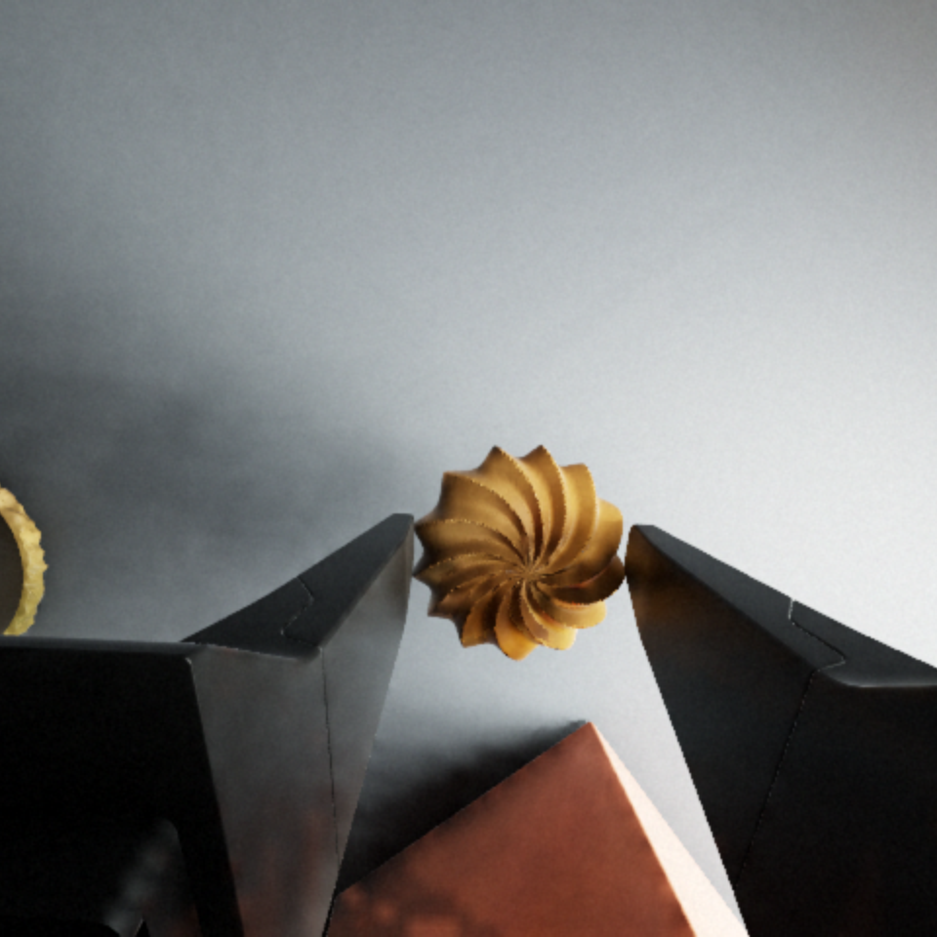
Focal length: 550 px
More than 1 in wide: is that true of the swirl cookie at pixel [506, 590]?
Yes.
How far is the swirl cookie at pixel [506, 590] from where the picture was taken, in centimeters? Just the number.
10.2
